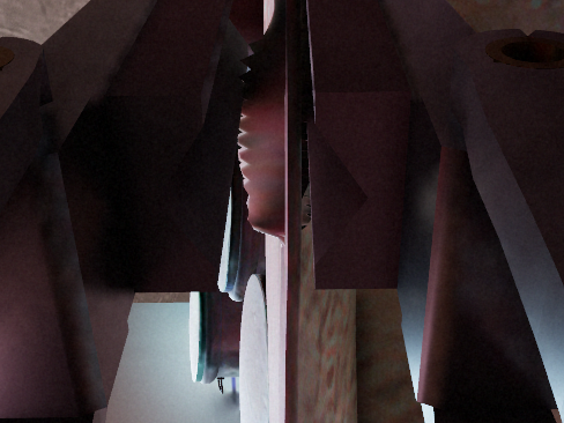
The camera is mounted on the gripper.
the spot at column 454, row 31 distance from viewpoint = 6.7cm
the spot at column 213, row 188 z distance from camera = 7.5cm
measured distance the spot at column 492, row 391 to the spot at column 396, row 75 = 2.6cm
foreground pick, the spot at column 351, row 199 vs the spot at column 318, row 375 = the spot at column 351, row 199
the spot at column 168, row 229 range from camera = 6.4cm
the spot at column 396, row 75 depth estimate = 6.0cm
dist the spot at column 318, row 375 to the spot at column 454, row 31 = 20.2cm
